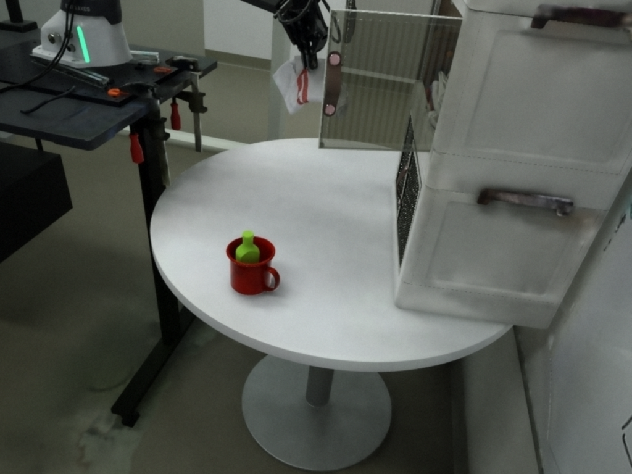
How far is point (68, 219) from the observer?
2294 mm

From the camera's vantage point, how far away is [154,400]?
1558 mm

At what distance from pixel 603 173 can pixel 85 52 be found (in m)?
1.071

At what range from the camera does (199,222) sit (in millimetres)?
1114

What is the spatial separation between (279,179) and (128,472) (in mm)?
928

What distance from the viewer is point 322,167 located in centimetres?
139.7

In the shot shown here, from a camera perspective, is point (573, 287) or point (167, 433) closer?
point (573, 287)

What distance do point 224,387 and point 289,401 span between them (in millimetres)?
228

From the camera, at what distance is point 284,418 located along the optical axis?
153.1 centimetres

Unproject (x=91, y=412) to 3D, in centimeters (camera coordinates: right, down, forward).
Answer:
(-69.7, 54.5, 150.0)

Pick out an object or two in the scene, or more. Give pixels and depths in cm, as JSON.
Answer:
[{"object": "red mug", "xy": [256, 276], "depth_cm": 90.0}]

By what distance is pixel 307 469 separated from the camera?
4.621ft

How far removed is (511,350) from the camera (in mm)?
1216

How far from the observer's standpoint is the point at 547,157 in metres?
0.735

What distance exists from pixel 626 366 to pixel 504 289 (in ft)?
0.785

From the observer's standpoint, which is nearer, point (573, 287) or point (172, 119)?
point (573, 287)

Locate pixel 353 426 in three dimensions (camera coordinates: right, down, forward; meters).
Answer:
(0.120, 0.602, 1.532)

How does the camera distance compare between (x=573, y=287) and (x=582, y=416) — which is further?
(x=573, y=287)
